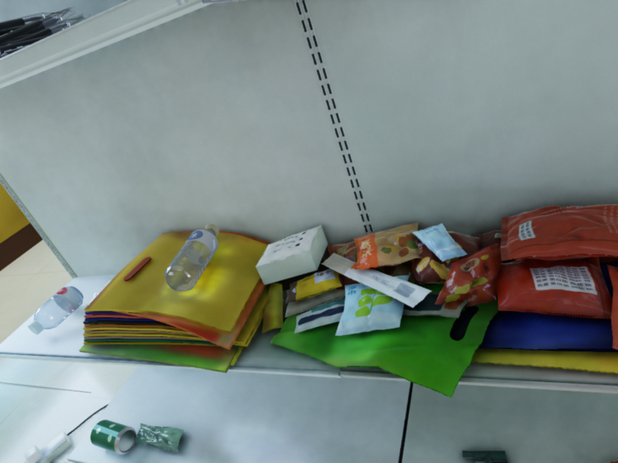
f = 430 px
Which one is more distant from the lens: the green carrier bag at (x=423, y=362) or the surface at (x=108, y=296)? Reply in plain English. The surface at (x=108, y=296), I'd say.
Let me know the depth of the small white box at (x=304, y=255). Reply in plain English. About 0.783 m.
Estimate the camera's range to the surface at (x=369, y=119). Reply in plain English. It's roughly 0.697 m from the lens.
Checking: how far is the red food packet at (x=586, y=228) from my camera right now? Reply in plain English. I'd say 0.571 m.
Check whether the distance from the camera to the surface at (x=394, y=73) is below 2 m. yes
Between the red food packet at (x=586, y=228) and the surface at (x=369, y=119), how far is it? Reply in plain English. Somewhere around 0.349 m.
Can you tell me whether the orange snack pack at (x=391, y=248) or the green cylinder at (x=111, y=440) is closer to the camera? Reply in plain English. The orange snack pack is nearer.
